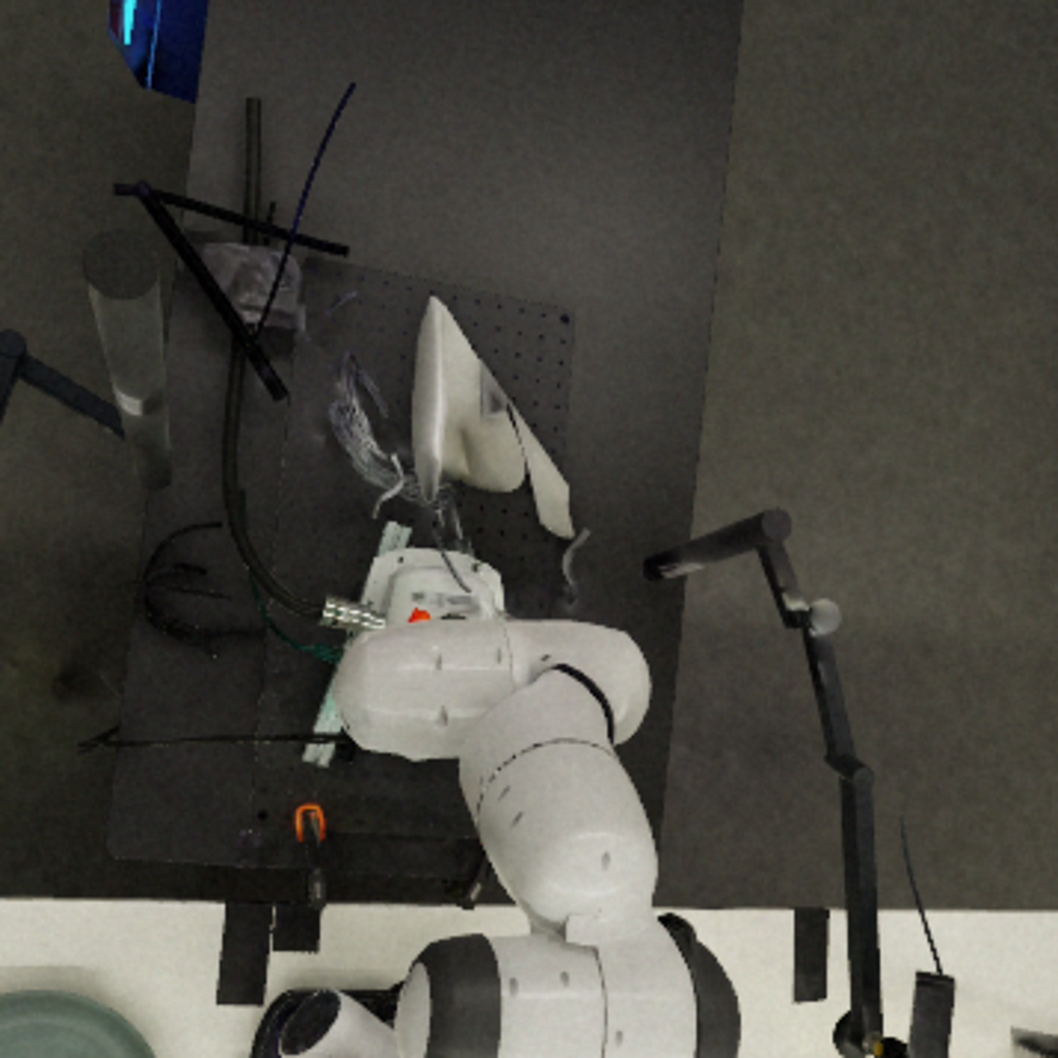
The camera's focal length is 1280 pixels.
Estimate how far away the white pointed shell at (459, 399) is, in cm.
140.2
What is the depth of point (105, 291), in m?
0.629
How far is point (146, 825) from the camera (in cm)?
131.2
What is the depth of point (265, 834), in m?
1.353
